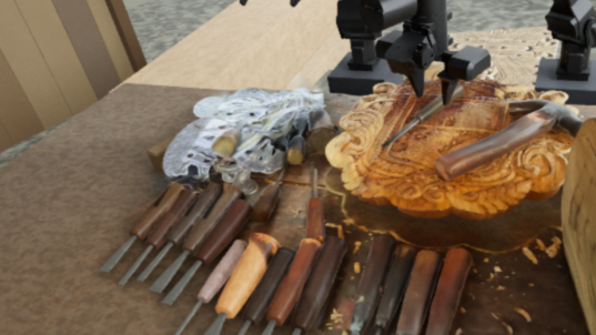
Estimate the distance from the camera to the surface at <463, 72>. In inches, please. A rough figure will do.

29 inches

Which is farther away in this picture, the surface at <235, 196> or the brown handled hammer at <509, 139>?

the surface at <235, 196>

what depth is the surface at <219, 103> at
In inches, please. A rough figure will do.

46 inches

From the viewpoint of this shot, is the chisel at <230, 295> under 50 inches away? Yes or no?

yes

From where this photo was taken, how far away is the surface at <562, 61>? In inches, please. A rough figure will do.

40 inches

